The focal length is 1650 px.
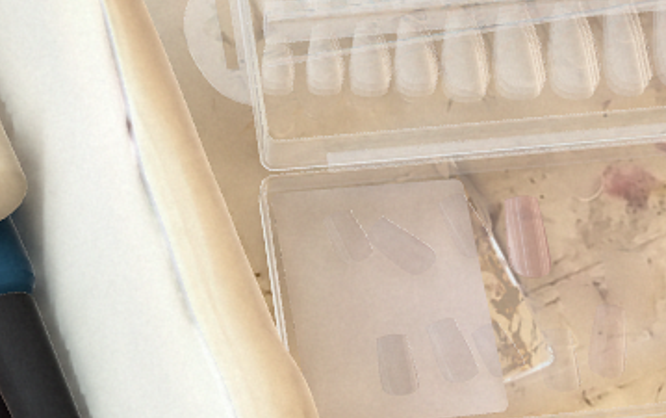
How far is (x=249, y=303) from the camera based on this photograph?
320 millimetres

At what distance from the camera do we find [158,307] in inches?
12.97

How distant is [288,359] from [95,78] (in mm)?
75

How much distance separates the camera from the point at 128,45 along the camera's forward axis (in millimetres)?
337

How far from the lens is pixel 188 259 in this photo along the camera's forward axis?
0.32 metres

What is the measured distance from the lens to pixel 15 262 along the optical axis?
41.6cm

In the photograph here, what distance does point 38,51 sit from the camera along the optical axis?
1.256ft

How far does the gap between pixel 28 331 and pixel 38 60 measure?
0.07 metres

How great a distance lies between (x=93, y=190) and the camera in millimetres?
361

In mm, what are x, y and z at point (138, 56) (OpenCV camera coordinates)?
(-40, -31, 337)

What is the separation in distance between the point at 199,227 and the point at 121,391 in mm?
70

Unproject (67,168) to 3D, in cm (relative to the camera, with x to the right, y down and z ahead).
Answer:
(-6.1, -0.9, 38.0)

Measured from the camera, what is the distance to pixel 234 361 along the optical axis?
1.014 feet

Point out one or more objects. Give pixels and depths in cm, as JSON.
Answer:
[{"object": "blue polish bottle", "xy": [28, 378], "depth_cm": 40.2}]
